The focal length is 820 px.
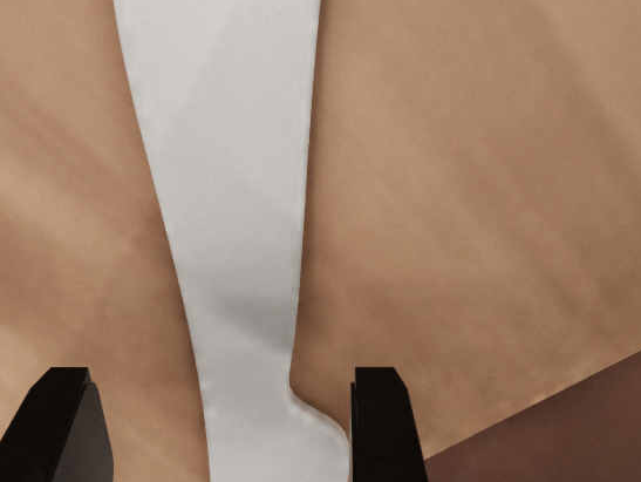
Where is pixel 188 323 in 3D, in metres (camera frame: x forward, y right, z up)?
(0.130, -0.021, -0.013)

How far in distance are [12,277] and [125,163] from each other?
0.029 meters

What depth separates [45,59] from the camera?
0.109m

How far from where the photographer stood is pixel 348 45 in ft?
0.352

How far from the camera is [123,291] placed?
0.428 feet

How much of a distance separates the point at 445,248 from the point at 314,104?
0.101 feet

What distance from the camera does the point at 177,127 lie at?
0.110m

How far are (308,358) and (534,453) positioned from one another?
6.3cm

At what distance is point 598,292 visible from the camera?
0.129 metres

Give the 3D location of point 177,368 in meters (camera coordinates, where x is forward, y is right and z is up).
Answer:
(0.139, -0.024, -0.022)

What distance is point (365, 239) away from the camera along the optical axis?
0.124 metres

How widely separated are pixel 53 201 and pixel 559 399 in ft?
0.338

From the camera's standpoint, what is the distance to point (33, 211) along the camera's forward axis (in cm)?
12.2

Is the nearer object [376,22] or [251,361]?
[376,22]

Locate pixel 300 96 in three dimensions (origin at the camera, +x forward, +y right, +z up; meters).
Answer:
(0.107, -0.003, 0.019)

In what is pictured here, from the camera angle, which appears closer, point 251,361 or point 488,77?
point 488,77

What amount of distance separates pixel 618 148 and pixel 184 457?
0.306 ft

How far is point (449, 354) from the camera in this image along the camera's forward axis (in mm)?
137

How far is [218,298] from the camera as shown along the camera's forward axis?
0.126 meters

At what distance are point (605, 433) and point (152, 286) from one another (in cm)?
9.8
